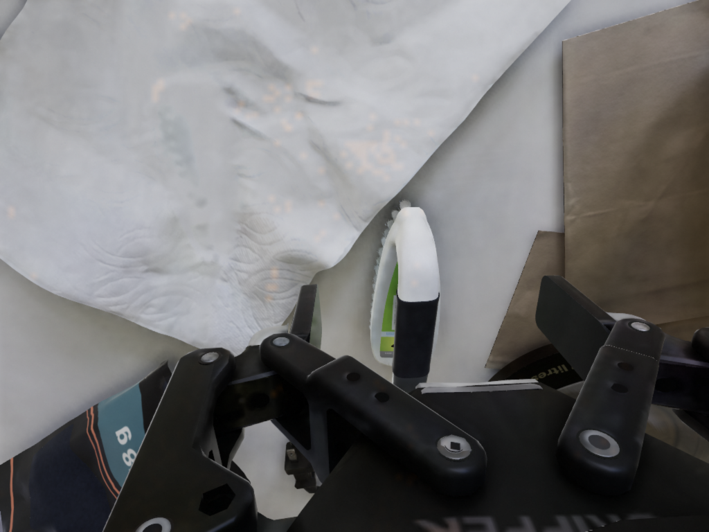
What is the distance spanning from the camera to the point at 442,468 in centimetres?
6.8

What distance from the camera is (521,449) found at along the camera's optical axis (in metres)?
0.079

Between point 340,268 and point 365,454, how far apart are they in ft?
0.585

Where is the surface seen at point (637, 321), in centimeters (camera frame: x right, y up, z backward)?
(8.0, -1.6, -11.6)

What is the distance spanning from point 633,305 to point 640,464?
9.29 inches

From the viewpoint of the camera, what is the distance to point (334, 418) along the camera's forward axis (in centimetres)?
9.4

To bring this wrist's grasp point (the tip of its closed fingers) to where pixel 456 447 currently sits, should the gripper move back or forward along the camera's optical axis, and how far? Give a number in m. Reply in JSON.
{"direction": "back", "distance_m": 0.100}

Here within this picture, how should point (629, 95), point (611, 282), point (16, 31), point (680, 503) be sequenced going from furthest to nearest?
1. point (611, 282)
2. point (629, 95)
3. point (16, 31)
4. point (680, 503)

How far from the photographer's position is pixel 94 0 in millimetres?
180

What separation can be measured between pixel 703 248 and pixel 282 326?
0.877 feet

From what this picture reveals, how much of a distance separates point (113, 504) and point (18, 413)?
11.0cm

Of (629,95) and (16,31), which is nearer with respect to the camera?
(16,31)

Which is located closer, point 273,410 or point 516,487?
point 516,487

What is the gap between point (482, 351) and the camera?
29.1 centimetres

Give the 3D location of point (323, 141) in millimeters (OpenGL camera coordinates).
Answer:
(-15, 61, -201)

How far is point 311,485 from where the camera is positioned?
1.086 feet

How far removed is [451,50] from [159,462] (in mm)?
189

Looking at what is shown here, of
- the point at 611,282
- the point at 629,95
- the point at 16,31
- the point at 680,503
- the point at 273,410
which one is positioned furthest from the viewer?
the point at 611,282

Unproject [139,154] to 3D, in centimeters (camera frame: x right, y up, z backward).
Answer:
(-11.3, 5.8, -21.5)

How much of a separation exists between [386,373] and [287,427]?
0.193 metres

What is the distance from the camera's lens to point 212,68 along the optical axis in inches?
7.75

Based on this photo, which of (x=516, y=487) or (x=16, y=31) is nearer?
(x=516, y=487)

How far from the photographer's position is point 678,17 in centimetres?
19.1

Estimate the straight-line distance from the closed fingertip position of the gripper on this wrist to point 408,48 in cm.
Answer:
10.9

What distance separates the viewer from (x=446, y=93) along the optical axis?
0.188 m

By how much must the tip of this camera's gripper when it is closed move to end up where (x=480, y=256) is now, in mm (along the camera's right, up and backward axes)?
(49, 15, -81)

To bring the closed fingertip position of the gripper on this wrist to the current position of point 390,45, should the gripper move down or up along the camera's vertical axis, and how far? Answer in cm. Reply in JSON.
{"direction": "up", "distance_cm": 11.1}
